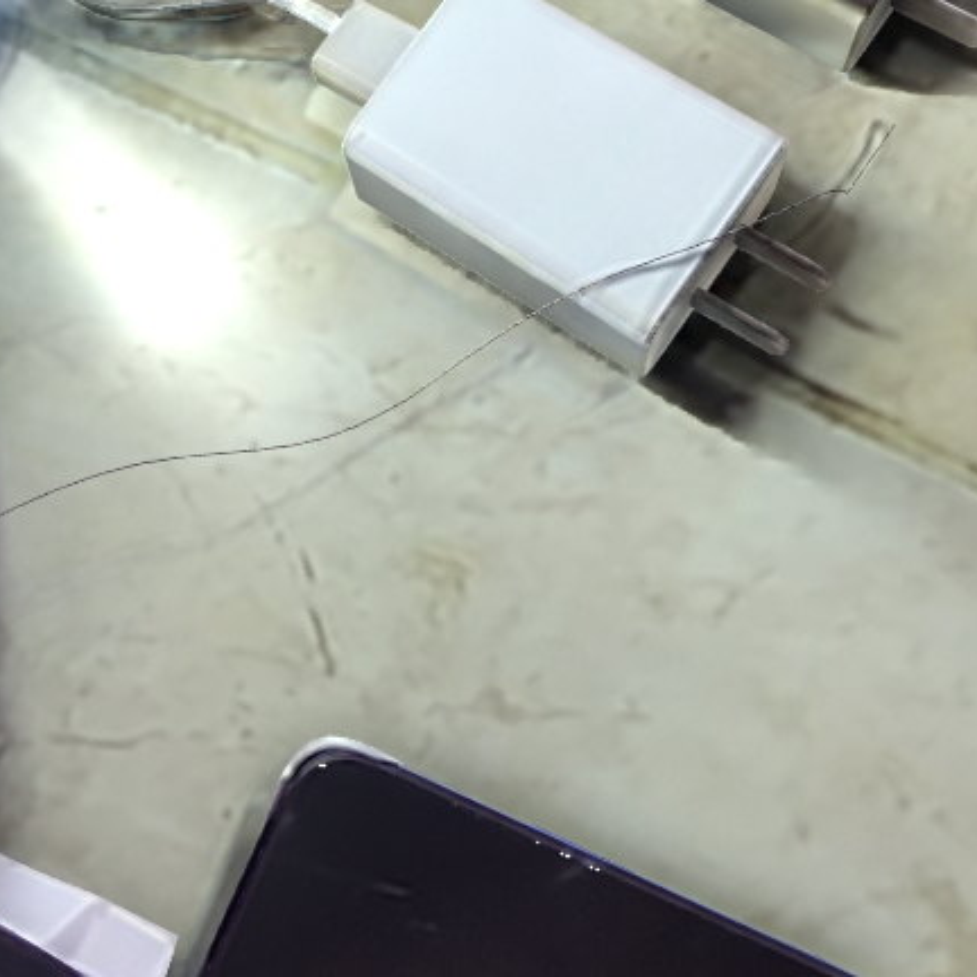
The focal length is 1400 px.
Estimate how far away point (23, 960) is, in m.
0.218
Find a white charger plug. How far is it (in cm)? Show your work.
Pixel: (473, 157)
Opposite edges: (337, 22), (724, 264)
Size in the image = sqrt((724 - 337)^2 + (264 - 22)^2) = 456 px
Physical size ≈ 7.6 cm
Distance = focal length * physical size / size in the image = 1400 * 7.6 / 456 = 23.3 cm
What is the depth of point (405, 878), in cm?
20.5
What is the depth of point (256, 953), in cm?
20.7
